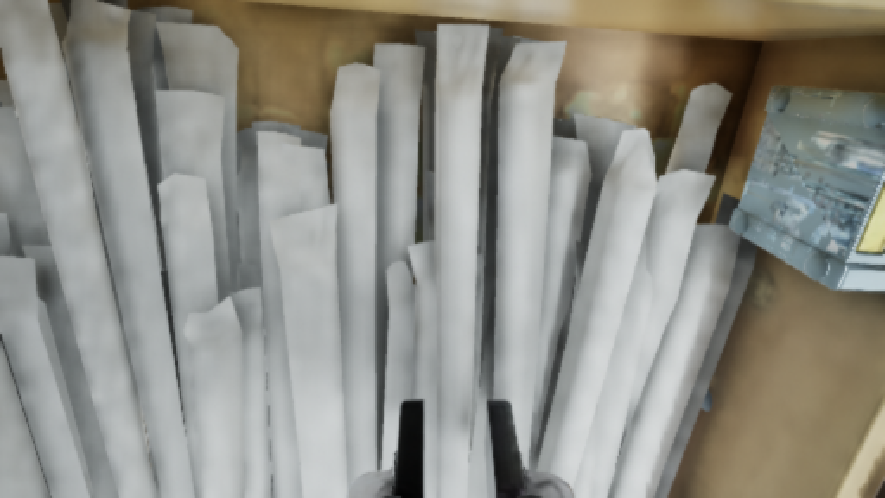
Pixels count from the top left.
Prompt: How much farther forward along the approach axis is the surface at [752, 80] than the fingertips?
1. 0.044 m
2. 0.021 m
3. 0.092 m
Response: 1.

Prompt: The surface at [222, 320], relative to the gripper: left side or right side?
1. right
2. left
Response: 2.

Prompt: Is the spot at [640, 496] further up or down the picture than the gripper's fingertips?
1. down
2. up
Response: 1.

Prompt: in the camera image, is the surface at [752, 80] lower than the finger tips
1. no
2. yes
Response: 1.

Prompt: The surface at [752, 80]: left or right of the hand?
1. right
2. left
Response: 1.

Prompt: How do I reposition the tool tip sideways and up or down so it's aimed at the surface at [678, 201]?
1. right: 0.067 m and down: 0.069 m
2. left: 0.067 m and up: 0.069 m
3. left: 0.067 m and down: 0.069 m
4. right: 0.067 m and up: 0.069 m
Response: 4.

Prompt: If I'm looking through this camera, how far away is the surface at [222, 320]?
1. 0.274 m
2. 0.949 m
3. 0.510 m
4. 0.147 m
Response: 4.

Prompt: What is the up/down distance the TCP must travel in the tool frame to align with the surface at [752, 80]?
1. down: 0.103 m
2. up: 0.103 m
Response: 2.

